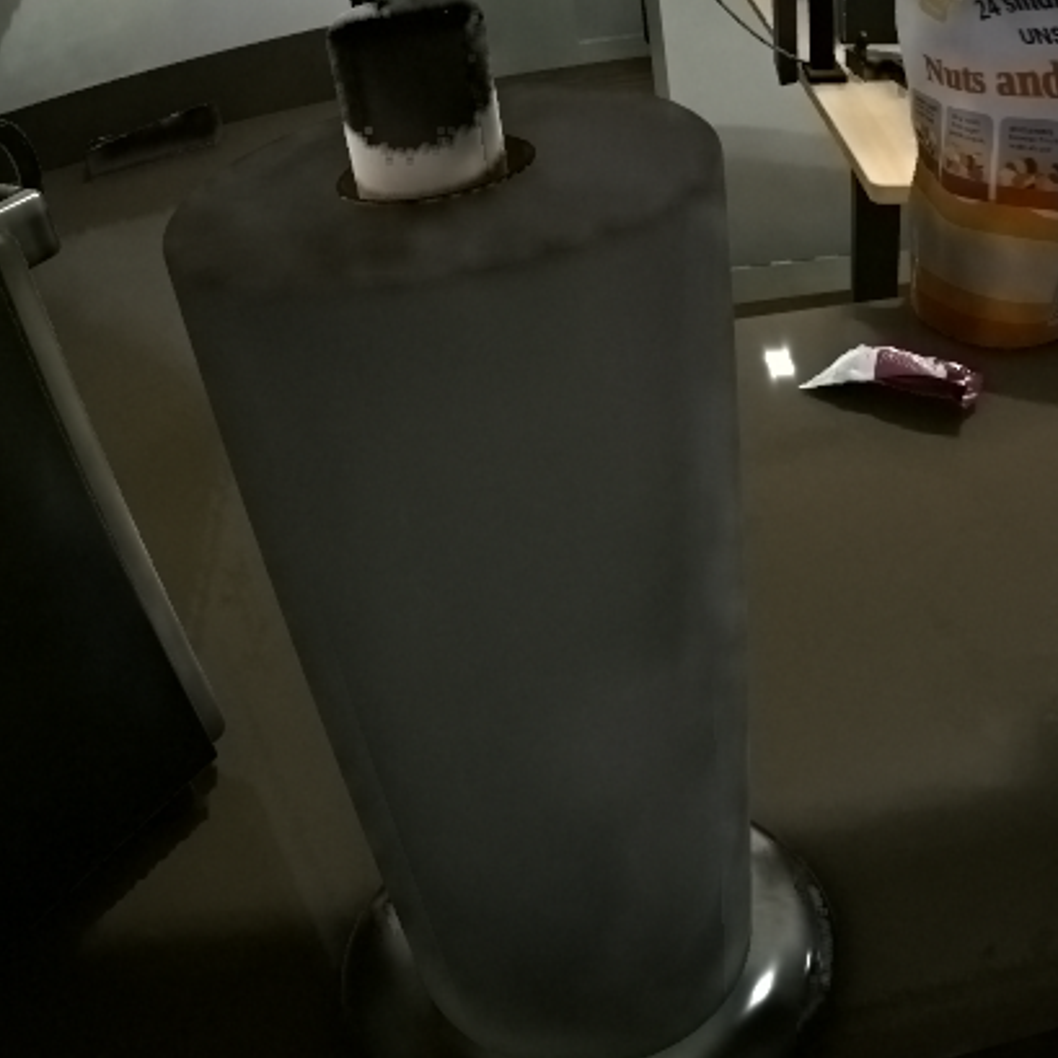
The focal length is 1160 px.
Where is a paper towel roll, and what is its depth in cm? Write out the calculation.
Pixel: (482, 720)
Opposite edges: (275, 594), (744, 563)
Size in pixels = sqrt((744 - 275)**2 + (594 - 563)**2) = 470 px
Physical size ~ 11.4 cm
Depth = focal length * physical size / size in pixels = 1160 * 11.4 / 470 = 28.1 cm
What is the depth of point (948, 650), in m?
0.540
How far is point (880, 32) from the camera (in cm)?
143.6
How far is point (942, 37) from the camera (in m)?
0.648
